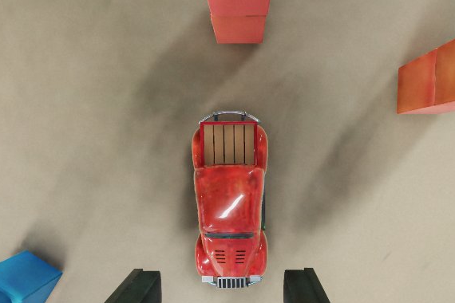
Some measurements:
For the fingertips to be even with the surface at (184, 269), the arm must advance 4 cm.
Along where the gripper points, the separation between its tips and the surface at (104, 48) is 4 cm.
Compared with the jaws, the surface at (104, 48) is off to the left.
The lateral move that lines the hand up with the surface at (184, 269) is 3 cm to the left.
